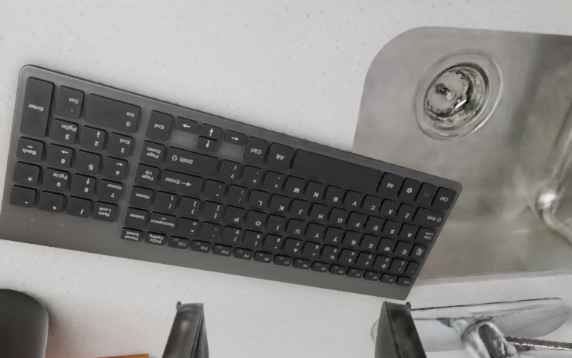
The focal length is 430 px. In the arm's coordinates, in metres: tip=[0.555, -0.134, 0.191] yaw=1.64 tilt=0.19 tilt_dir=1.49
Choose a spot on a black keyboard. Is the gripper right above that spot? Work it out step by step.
Black keyboard: at (267, 227)
Spot straight below the gripper: (231, 81)
Error right in the image ≈ 0.022 m
Error up in the image ≈ -0.121 m
Image right, in the arm's axes = (cos(yaw), sin(yaw)) = (cos(1.64), sin(1.64)) = (-0.069, 0.998)
Image up, in the arm's axes = (-sin(yaw), cos(yaw)) = (-0.998, -0.069)
Move = error right · image right + error up · image up = 0.022 · (-0.069, 0.998) + (-0.121) · (-0.998, -0.069) = (0.119, 0.030) m
Target = tip + move = (0.555, -0.134) + (0.119, 0.030) = (0.674, -0.104) m
Distance to move = √(0.119² + 0.030²) = 0.123 m
Lined up (within 0.02 m)? 0.123 ≥ 0.02, so no
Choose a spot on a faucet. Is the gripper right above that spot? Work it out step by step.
Faucet: at (478, 343)
Spot straight below the gripper: (231, 81)
Error right in the image ≈ 0.248 m
Error up in the image ≈ -0.294 m
Image right, in the arm's axes = (cos(yaw), sin(yaw)) = (cos(1.64), sin(1.64)) = (-0.069, 0.998)
Image up, in the arm's axes = (-sin(yaw), cos(yaw)) = (-0.998, -0.069)
Move = error right · image right + error up · image up = 0.248 · (-0.069, 0.998) + (-0.294) · (-0.998, -0.069) = (0.276, 0.268) m
Target = tip + move = (0.555, -0.134) + (0.276, 0.268) = (0.831, 0.134) m
Distance to move = √(0.276² + 0.268²) = 0.385 m
Lined up (within 0.02 m)? 0.385 ≥ 0.02, so no
